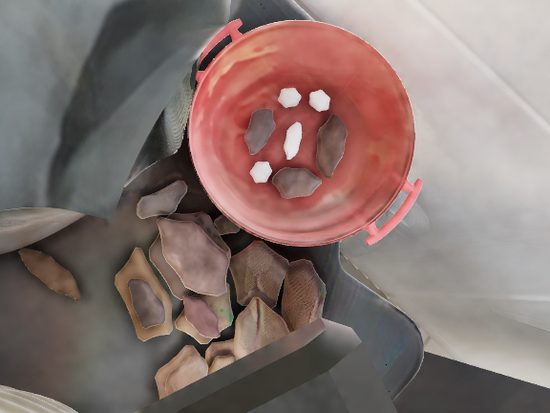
**Question:** Need depth of pixel (x=455, y=404) from the camera.
[1] 12 inches
[2] 24 inches
**Answer:** 2

**Question:** Estimate how far from the lens pixel (x=89, y=46) is.
[1] 10 inches
[2] 2 inches
[3] 5 inches
[4] 1 inch
**Answer:** 1

**Question:** How far is the reddish stone at (x=207, y=320) from me, looking through this camera?
[1] 17 inches
[2] 33 inches
[3] 62 inches
**Answer:** 1

**Question:** Next, the distance between the thin brown shard at (x=35, y=262) and the reddish stone at (x=207, y=320).
[1] 2 inches
[2] 3 inches
[3] 5 inches
**Answer:** 3

**Question:** Is pixel (x=96, y=185) further away from the camera than the thin brown shard at (x=35, y=262)?
[1] No
[2] Yes
**Answer:** 1

